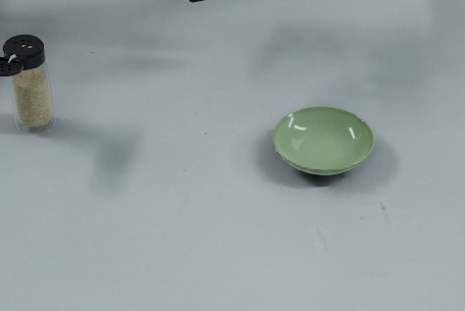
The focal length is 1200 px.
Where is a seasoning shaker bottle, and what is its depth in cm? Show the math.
Position in the image: (32, 103)
Edge pixels: (4, 43), (54, 125)
Span in the image = sqrt((54 - 4)^2 + (125 - 43)^2) = 96 px
Actual span: about 9.8 cm
Distance = focal length * actual span / span in the image = 1200 * 9.8 / 96 = 122.5 cm
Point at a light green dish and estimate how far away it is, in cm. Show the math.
Position in the image: (344, 143)
Edge pixels: (271, 140), (374, 140)
Span in the image = 374 - 271 = 103 px
Actual span: about 10.1 cm
Distance = focal length * actual span / span in the image = 1200 * 10.1 / 103 = 117.7 cm
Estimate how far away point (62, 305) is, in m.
1.027
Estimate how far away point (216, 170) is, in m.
1.167
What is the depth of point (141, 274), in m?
1.059
